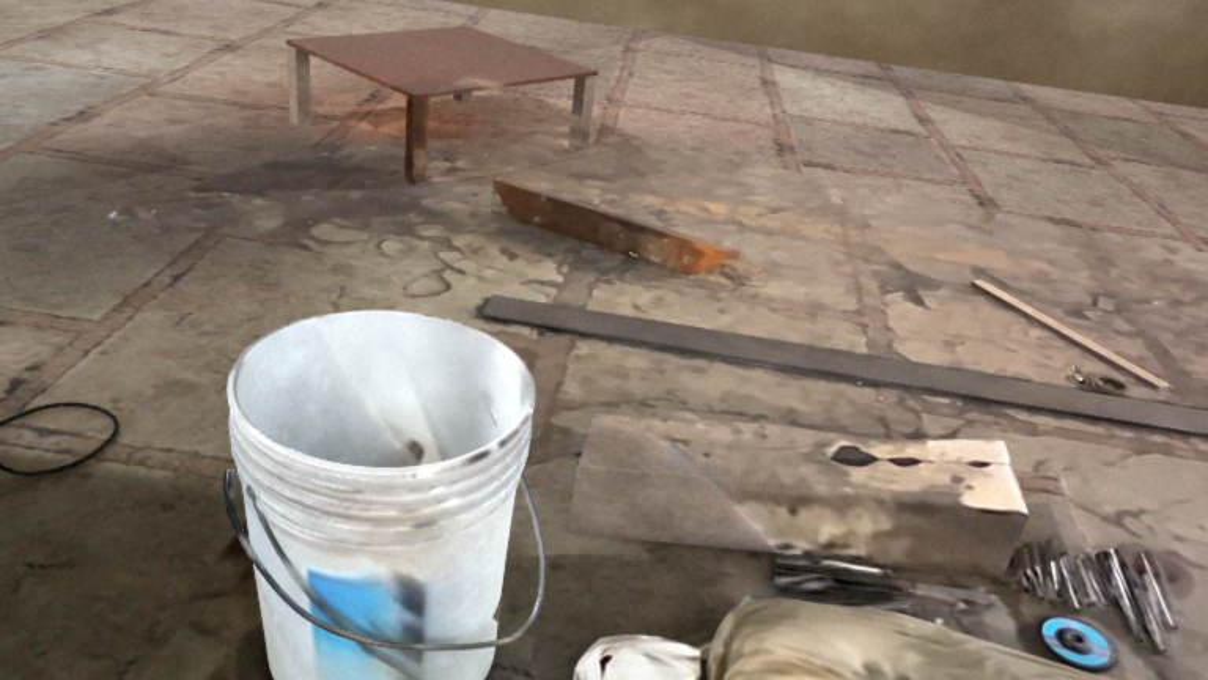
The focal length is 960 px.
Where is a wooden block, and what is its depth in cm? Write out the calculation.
Location: (979, 509)
Opposite edges: (577, 463), (1028, 514)
Size in pixels = √((1028 − 577)² + (514 − 463)²) = 454 px
Actual size ≈ 63.9 cm
Depth = focal length × actual size / size in pixels = 960 × 63.9 / 454 = 135.1 cm
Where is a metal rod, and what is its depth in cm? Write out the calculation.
Location: (870, 587)
Opposite edges: (769, 576), (902, 592)
Size in pixels = √((902 − 769)² + (592 − 576)²) = 134 px
Actual size ≈ 19.3 cm
Depth = focal length × actual size / size in pixels = 960 × 19.3 / 134 = 138.3 cm
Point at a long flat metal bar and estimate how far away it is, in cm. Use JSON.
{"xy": [898, 370], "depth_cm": 193.0}
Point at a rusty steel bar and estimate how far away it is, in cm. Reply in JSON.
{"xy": [708, 269], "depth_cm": 220.2}
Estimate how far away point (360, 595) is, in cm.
94.5
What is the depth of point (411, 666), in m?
1.02
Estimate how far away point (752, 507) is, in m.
1.37
